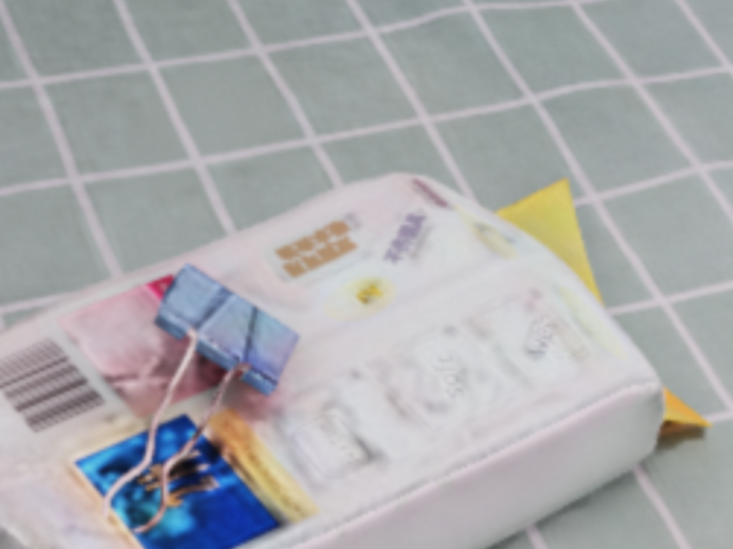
Give the 3D distance separating point (x=731, y=83) and the blue binder clip seen at (x=229, y=325). Answer in a sentence.
=> The vector from point (x=731, y=83) to the blue binder clip seen at (x=229, y=325) has a length of 269 millimeters.
What's the straight distance from point (x=176, y=132) over to point (x=457, y=284)? Tell me briefly.
=> Point (x=176, y=132) and point (x=457, y=284) are 142 millimeters apart.
Find the distance between the blue binder clip seen at (x=229, y=325) and the camera. Answer in a sentence.
=> The photo places the blue binder clip seen at (x=229, y=325) at a depth of 544 millimeters.
What distance is point (x=232, y=211) from the camera at? Answer in a sentence.
=> In this image, the depth of point (x=232, y=211) is roughly 675 millimeters.
depth of point (x=731, y=83)
Answer in a sentence.
=> In this image, the depth of point (x=731, y=83) is roughly 748 millimeters.
Say whether point (x=176, y=132) is located less than 400 millimeters from the camera that shot this. Yes or no?
=> No
